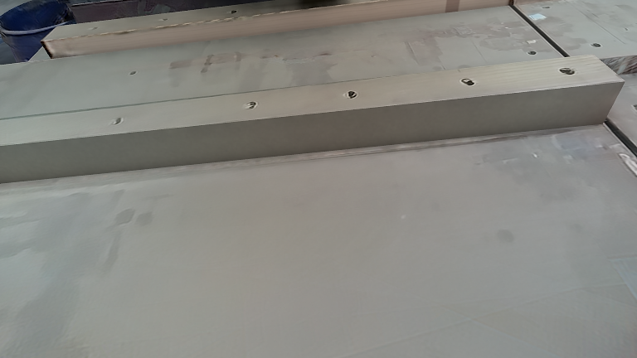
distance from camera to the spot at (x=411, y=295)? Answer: 0.203m
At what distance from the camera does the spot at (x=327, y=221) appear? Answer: 0.244m
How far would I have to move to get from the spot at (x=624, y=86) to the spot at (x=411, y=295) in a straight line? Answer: 0.269m
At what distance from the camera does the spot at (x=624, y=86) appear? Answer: 0.314m
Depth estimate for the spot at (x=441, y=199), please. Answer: 0.248m
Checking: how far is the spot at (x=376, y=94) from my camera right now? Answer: 0.275m
